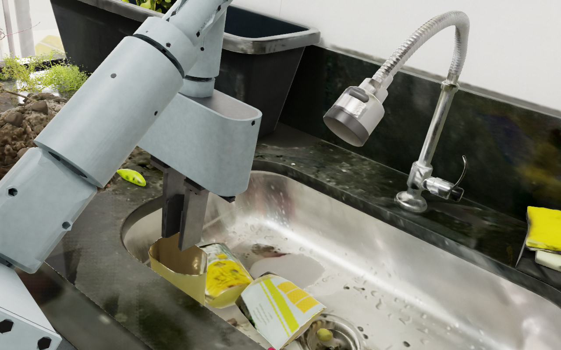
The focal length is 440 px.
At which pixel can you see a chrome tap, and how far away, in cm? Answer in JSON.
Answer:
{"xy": [438, 185], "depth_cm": 66.4}

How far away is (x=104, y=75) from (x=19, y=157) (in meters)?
0.42

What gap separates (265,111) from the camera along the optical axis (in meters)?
0.81

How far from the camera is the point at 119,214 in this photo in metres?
0.58

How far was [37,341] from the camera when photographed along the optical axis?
17.6 cm

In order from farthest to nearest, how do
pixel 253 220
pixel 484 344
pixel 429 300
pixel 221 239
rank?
pixel 253 220, pixel 221 239, pixel 429 300, pixel 484 344

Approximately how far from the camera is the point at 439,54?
0.72 meters

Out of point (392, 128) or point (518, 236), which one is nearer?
point (518, 236)

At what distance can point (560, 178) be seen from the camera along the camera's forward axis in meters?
0.66

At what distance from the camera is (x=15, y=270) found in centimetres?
44.2

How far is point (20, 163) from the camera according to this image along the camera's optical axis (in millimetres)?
279

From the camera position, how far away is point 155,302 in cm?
45.8

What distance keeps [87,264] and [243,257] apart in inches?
11.03

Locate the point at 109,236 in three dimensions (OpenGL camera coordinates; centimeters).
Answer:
(-20.6, -7.4, -53.8)

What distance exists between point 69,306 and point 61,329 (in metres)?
0.03

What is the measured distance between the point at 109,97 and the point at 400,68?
581 millimetres

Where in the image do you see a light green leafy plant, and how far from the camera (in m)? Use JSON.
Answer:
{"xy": [71, 75], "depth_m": 0.902}

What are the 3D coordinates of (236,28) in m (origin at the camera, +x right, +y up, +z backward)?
(-0.088, 0.295, -0.894)

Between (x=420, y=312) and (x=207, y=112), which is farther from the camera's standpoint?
(x=420, y=312)
